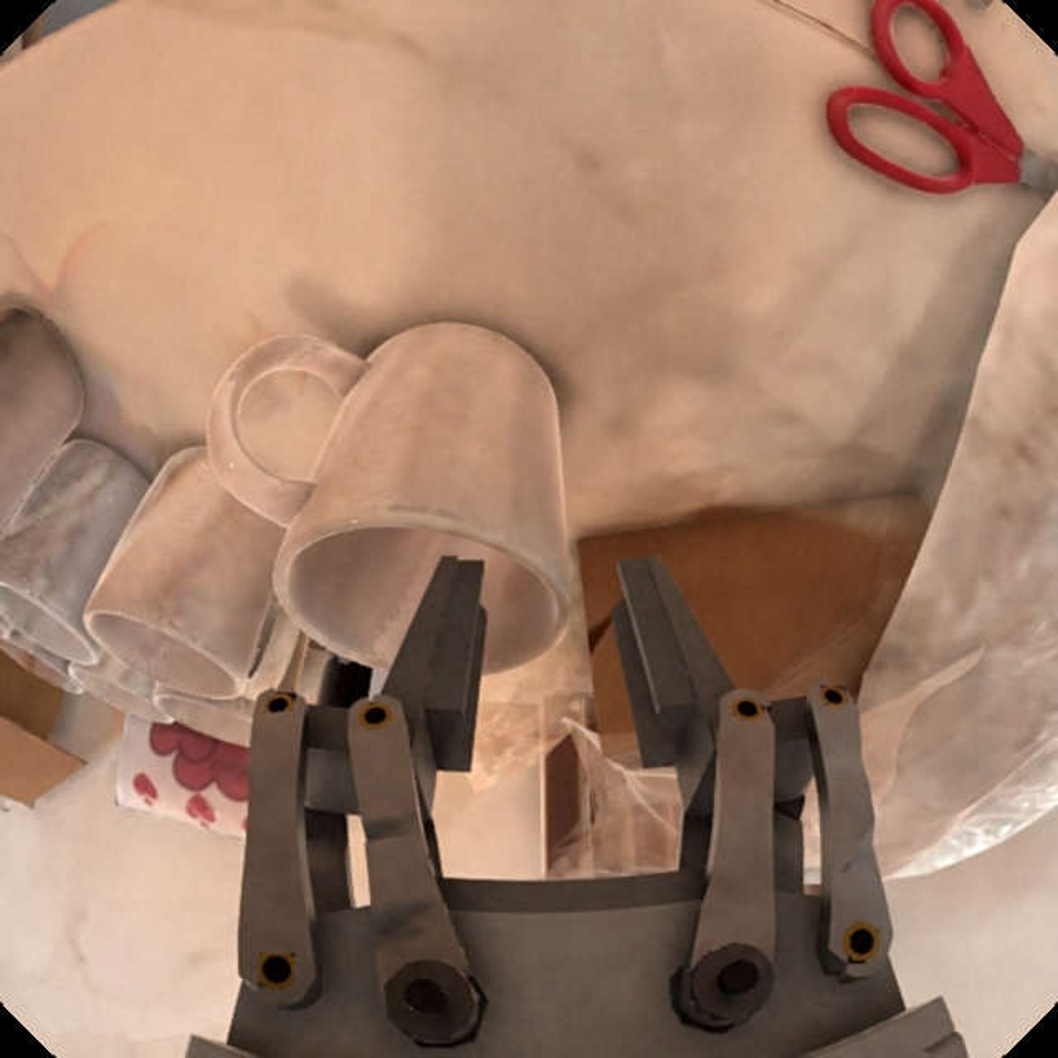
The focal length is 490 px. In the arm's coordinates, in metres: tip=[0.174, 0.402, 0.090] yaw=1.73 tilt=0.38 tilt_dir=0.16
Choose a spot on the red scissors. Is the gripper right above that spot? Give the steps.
Red scissors: at (862, 93)
Where the gripper would land: (545, 448)
Offset right in the picture ≈ 0.092 m
Offset up in the picture ≈ 0.143 m
Picture right, in the arm's axes = (cos(yaw), sin(yaw)) = (cos(1.73), sin(1.73)) = (-0.159, 0.987)
Picture up, in the arm's axes = (-sin(yaw), cos(yaw)) = (-0.987, -0.159)
Move = offset right × picture right + offset up × picture up = 0.092 × (-0.159, 0.987) + 0.143 × (-0.987, -0.159) = (-0.156, 0.068) m
Target = tip + move = (0.174, 0.402) + (-0.156, 0.068) = (0.018, 0.470) m
Length of the move = √((-0.156)² + 0.068²) = 0.170 m
Lined up (within 0.02 m)? 0.170 ≥ 0.02, so no
